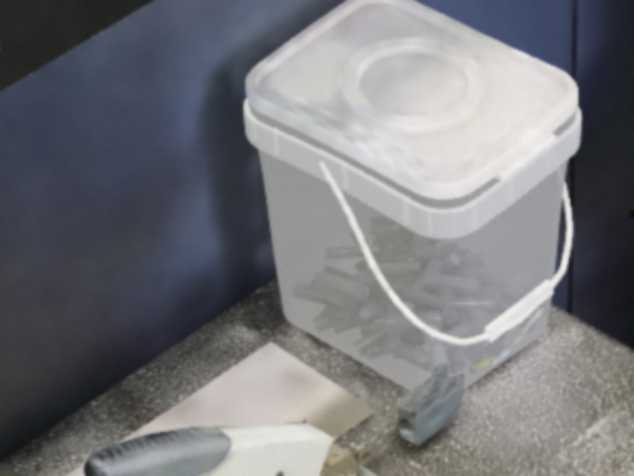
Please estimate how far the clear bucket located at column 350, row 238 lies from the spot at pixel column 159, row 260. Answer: 0.6 feet
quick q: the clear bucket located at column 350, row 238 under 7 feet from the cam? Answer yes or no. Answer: no
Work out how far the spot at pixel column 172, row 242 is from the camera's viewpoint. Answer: 10.4 feet
